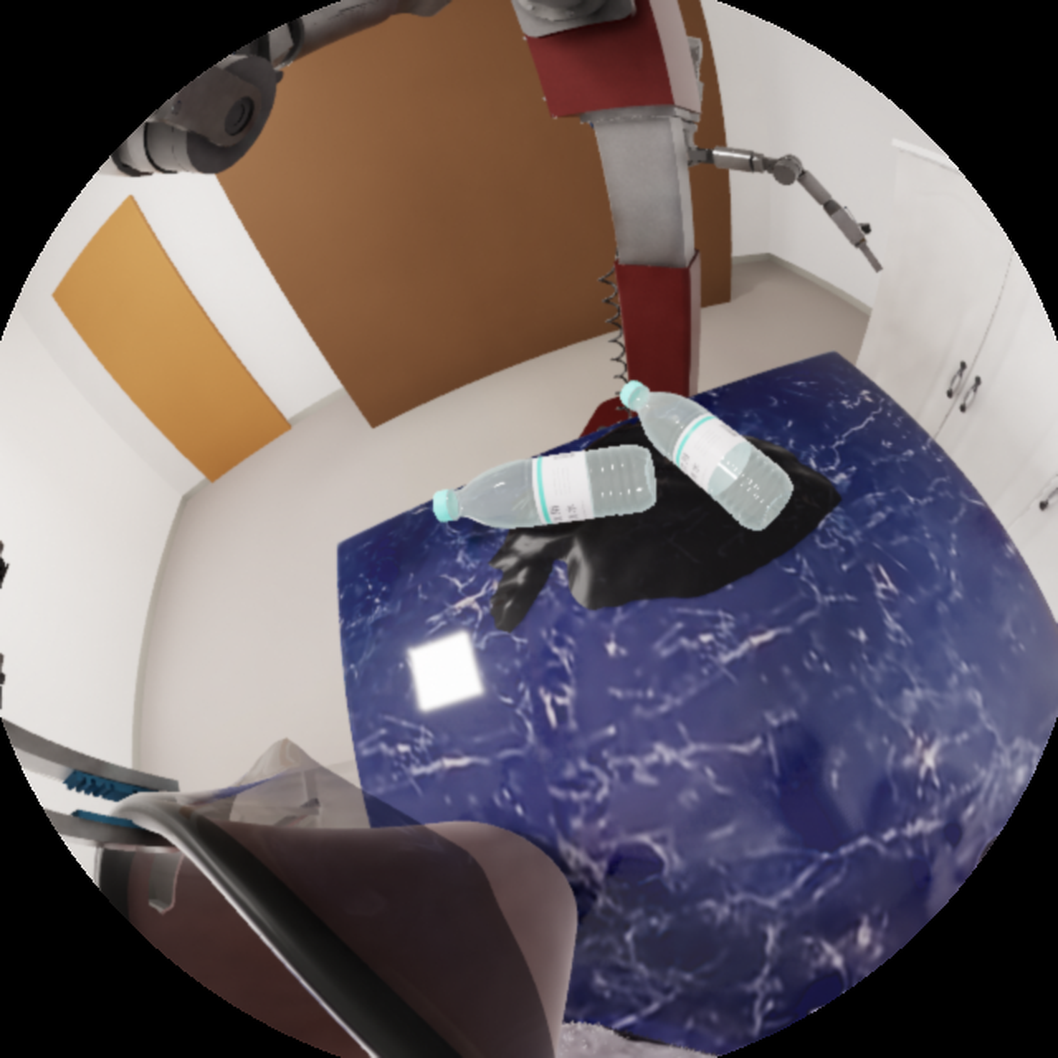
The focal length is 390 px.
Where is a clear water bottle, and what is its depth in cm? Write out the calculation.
Position in the image: (503, 506)
Edges: (446, 505), (654, 475)
Size in pixels = sqrt((654 - 446)**2 + (505 - 475)**2) = 210 px
Actual size ~ 19.5 cm
Distance from the camera = focal length * actual size / size in pixels = 390 * 19.5 / 210 = 36.2 cm
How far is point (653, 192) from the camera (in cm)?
41.3
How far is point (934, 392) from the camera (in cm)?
66.4
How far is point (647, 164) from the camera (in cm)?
37.5
